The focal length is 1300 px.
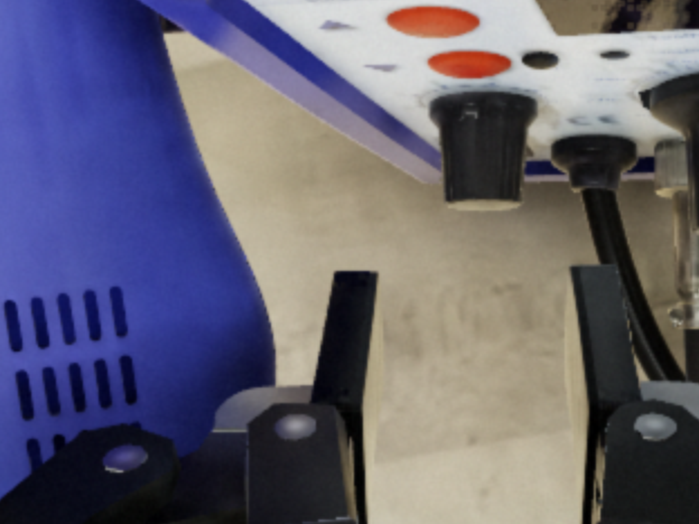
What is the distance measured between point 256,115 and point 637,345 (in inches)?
4.02

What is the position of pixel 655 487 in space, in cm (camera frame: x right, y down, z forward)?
(3.4, 2.5, 14.1)

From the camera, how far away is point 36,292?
18.0 centimetres

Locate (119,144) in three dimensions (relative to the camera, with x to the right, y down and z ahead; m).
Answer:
(-0.031, -0.016, 0.181)

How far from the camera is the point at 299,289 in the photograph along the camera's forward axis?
0.918 feet

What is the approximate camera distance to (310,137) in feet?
0.929

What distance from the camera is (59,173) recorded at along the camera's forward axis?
17.8 centimetres

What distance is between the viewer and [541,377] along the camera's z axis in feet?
0.855

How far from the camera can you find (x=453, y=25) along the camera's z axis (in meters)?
0.163

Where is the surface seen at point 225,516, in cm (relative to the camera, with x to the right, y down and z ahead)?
(-1.4, 2.9, 15.1)

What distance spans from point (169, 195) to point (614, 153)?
8.3 centimetres

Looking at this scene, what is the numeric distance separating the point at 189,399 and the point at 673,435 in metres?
0.072

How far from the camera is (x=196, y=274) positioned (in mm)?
187

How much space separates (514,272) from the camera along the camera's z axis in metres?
0.265

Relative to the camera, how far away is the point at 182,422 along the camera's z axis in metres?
0.189
